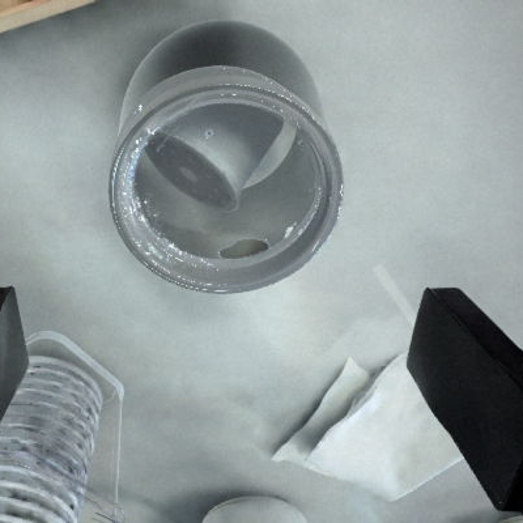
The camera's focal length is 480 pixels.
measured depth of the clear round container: 16.7 cm
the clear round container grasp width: 8.0 cm
